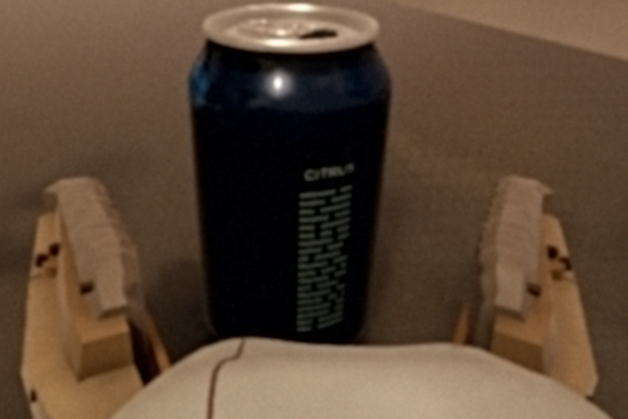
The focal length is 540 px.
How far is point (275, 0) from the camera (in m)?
0.907
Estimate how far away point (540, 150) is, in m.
0.374
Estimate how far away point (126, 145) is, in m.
0.377
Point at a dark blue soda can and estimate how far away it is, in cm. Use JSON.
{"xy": [315, 203], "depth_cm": 15.9}
